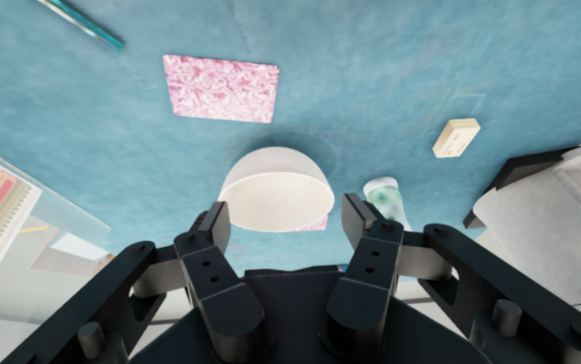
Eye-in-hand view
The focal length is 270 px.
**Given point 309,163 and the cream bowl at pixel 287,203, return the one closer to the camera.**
point 309,163

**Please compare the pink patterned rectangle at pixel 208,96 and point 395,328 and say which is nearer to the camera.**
point 395,328

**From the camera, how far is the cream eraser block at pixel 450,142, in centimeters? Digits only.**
27.4

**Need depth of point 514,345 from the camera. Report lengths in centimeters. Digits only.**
6.7

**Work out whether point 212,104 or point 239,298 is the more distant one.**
point 212,104

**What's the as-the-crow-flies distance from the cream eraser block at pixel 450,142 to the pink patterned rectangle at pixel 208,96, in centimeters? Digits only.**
23.3

